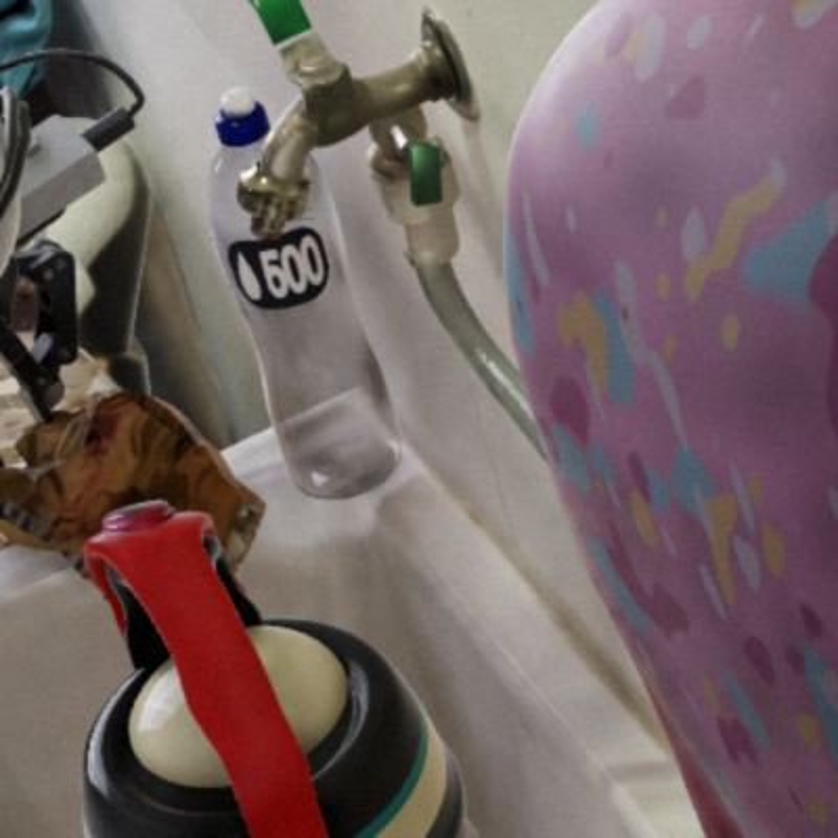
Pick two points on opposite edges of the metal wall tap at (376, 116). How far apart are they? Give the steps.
True size ≈ 10.1 cm
Opposite edges: (236, 192), (468, 67)
Apparent size = sqrt((468 - 236)^2 + (192 - 67)^2) = 264 px
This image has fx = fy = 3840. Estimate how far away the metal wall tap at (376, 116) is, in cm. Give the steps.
Depth = focal length * true size / apparent size = 3840 * 10.1 / 264 = 146.9 cm
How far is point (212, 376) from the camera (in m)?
2.326
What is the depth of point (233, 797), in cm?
154.7
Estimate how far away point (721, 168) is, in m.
1.005
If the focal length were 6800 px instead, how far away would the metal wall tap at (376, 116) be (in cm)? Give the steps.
Depth = focal length * true size / apparent size = 6800 * 10.1 / 264 = 260.2 cm
